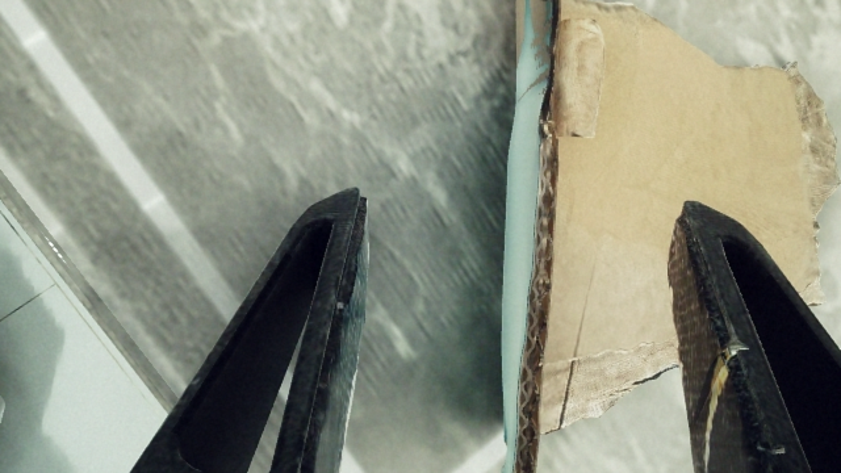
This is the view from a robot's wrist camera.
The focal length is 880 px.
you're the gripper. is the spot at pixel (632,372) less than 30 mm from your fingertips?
no

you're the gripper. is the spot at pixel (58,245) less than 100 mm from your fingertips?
yes

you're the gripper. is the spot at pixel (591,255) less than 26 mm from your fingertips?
no

